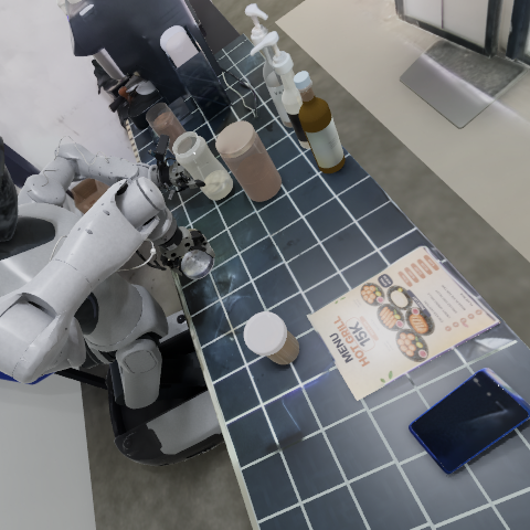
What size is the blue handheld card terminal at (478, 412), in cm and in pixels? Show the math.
Actual size ~ 17.4 cm
Edge pixels: (427, 453), (511, 388)
Apparent size = sqrt((511 - 427)**2 + (453 - 388)**2) = 106 px
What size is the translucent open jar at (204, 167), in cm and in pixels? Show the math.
Actual size ~ 21.5 cm
Edge pixels: (179, 137), (227, 195)
Apparent size = sqrt((227 - 179)**2 + (195 - 137)**2) = 75 px
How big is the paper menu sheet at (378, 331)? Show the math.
Actual size ~ 29.9 cm
Edge pixels: (333, 359), (461, 283)
Apparent size = sqrt((461 - 333)**2 + (359 - 283)**2) = 149 px
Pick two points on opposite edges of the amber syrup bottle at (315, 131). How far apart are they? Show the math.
Actual size ~ 7.2 cm
Edge pixels: (305, 135), (334, 125)
Apparent size = sqrt((334 - 305)**2 + (135 - 125)**2) = 31 px
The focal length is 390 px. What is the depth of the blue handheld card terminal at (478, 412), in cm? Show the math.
Depth = focal length * actual size / apparent size = 390 * 17.4 / 106 = 64.0 cm
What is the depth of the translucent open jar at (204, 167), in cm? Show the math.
Depth = focal length * actual size / apparent size = 390 * 21.5 / 75 = 111.8 cm
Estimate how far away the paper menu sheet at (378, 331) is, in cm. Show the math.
Depth = focal length * actual size / apparent size = 390 * 29.9 / 149 = 78.3 cm
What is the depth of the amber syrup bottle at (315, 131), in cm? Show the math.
Depth = focal length * actual size / apparent size = 390 * 7.2 / 31 = 90.6 cm
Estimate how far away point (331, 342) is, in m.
0.85
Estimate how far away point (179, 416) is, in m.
1.62
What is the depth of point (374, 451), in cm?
72.5
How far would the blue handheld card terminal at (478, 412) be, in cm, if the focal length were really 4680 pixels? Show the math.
Depth = focal length * actual size / apparent size = 4680 * 17.4 / 106 = 768.2 cm
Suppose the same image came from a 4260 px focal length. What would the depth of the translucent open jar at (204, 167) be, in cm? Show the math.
Depth = focal length * actual size / apparent size = 4260 * 21.5 / 75 = 1221.2 cm
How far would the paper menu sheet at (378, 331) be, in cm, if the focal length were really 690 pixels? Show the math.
Depth = focal length * actual size / apparent size = 690 * 29.9 / 149 = 138.5 cm
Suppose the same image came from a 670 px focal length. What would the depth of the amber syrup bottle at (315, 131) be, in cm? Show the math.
Depth = focal length * actual size / apparent size = 670 * 7.2 / 31 = 155.6 cm
